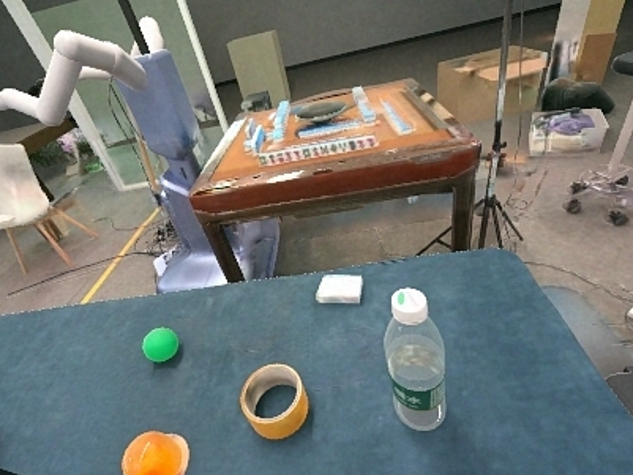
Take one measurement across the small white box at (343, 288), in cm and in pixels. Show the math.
Real size ≈ 8.0 cm
Opposite edges: (319, 288), (361, 288)
Size in pixels = 361 − 319 = 42 px
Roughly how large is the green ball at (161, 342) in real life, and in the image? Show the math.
Real size ≈ 5.7 cm
Opposite edges: (161, 328), (161, 361)
Size in pixels = 361 − 328 = 33 px
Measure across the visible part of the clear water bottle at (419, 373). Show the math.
Real size ≈ 6.0 cm
Opposite edges: (388, 373), (445, 373)
Size in pixels = 445 − 388 = 57 px
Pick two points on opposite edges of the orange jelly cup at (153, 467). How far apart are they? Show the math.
Real size ≈ 7.9 cm
Opposite edges: (123, 463), (184, 472)
Size in pixels = √((184 − 123)² + (472 − 463)²) = 62 px
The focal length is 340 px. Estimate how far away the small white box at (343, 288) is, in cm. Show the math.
Depth = focal length × real size / size in pixels = 340 × 8.0 / 42 = 64.8 cm
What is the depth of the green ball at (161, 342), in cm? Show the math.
Depth = focal length × real size / size in pixels = 340 × 5.7 / 33 = 58.7 cm
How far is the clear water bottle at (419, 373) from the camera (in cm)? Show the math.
Depth = focal length × real size / size in pixels = 340 × 6.0 / 57 = 35.8 cm
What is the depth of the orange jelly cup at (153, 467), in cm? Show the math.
Depth = focal length × real size / size in pixels = 340 × 7.9 / 62 = 43.3 cm
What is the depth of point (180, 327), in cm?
67.6
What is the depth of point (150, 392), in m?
0.570
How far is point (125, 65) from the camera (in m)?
1.214
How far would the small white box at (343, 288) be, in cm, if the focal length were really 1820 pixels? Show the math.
Depth = focal length × real size / size in pixels = 1820 × 8.0 / 42 = 346.7 cm
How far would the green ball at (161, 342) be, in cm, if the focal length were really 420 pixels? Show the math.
Depth = focal length × real size / size in pixels = 420 × 5.7 / 33 = 72.5 cm
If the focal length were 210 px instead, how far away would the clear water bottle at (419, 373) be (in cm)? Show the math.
Depth = focal length × real size / size in pixels = 210 × 6.0 / 57 = 22.1 cm
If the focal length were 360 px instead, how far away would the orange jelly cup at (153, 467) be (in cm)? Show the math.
Depth = focal length × real size / size in pixels = 360 × 7.9 / 62 = 45.9 cm
